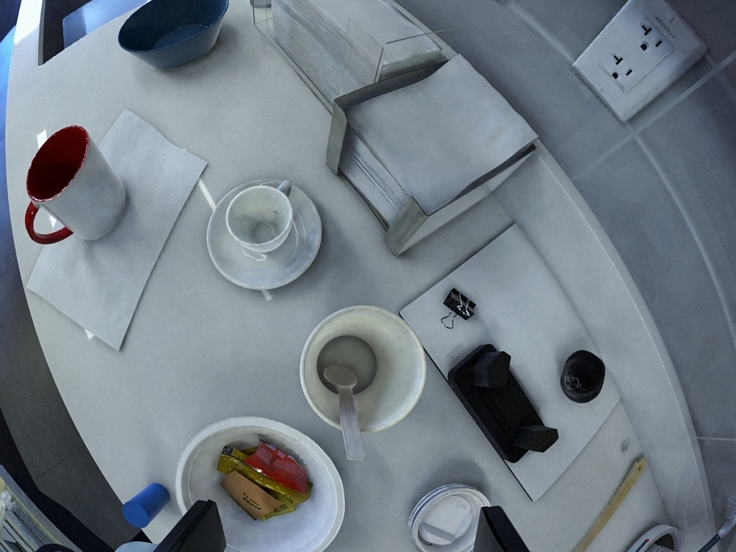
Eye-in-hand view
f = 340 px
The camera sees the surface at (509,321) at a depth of 37.1 cm.
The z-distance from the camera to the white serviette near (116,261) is 31.6 cm.
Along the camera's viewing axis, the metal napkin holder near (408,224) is 30.0 cm out.
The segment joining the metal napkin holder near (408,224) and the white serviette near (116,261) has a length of 32.3 cm.
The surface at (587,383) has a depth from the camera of 31.6 cm.
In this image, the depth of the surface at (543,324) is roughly 37.8 cm.
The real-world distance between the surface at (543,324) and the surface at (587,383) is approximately 9.3 cm.
